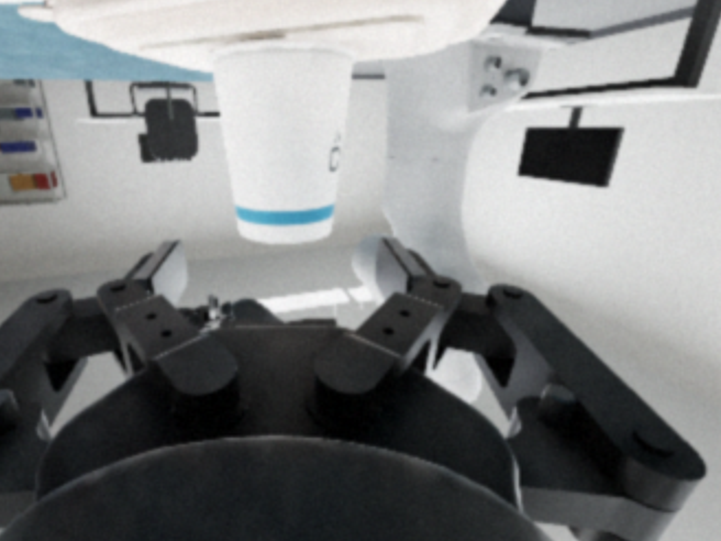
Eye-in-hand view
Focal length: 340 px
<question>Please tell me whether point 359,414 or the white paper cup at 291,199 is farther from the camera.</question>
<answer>white paper cup at 291,199</answer>
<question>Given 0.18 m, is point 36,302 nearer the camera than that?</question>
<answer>Yes.</answer>
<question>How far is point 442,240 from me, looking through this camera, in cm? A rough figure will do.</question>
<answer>49</answer>
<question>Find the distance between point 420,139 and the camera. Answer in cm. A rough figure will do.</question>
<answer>45</answer>
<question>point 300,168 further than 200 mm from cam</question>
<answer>No.</answer>
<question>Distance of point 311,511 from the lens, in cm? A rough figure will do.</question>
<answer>3</answer>
